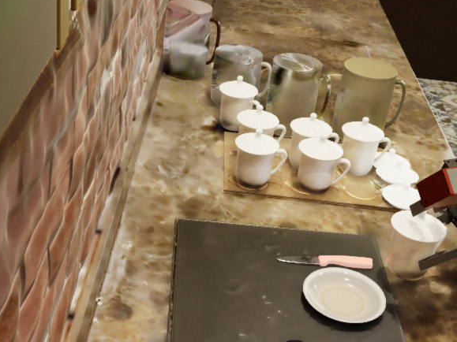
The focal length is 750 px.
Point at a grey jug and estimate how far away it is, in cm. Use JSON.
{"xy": [180, 13], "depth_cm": 203.7}
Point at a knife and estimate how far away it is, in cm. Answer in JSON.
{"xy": [342, 262], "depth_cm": 143.5}
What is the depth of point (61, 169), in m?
0.975
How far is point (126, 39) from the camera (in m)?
1.489
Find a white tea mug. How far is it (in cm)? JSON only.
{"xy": [252, 165], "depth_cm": 161.4}
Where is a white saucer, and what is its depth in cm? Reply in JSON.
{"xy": [339, 292], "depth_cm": 136.1}
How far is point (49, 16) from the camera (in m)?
0.819
